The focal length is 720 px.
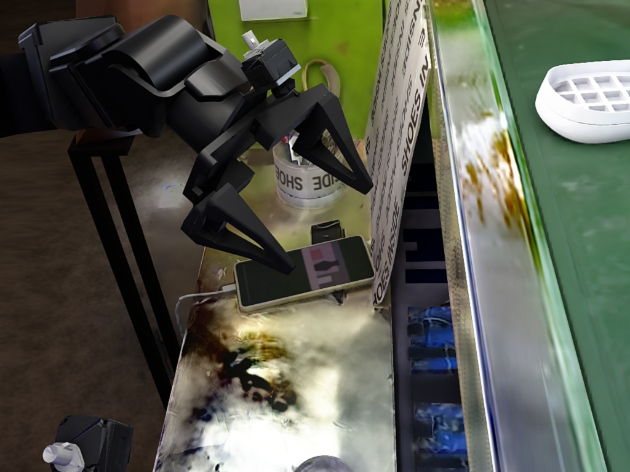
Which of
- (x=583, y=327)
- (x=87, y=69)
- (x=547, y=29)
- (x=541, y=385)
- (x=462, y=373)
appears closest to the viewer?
(x=541, y=385)

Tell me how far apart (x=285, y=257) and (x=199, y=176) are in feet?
0.282

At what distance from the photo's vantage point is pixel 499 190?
461 millimetres

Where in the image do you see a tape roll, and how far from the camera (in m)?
(315,203), 0.973 m

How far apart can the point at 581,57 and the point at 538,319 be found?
296 millimetres

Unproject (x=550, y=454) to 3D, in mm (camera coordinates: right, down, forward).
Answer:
(107, 99, 326)

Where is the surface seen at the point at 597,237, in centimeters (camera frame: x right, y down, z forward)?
(17.1, 0.1, 43.6)

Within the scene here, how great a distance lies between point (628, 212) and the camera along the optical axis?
0.450 m

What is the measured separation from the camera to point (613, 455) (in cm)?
33.2

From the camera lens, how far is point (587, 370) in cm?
36.7

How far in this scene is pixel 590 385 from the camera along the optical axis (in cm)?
36.1

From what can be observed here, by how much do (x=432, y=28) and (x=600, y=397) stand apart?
0.376 meters

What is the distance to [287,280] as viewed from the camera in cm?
86.6

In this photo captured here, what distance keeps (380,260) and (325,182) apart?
16.5cm

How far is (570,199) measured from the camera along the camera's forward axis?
0.463 meters

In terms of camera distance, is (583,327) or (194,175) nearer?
(583,327)

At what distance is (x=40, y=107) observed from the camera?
74.4 cm

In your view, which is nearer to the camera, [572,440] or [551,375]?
[572,440]
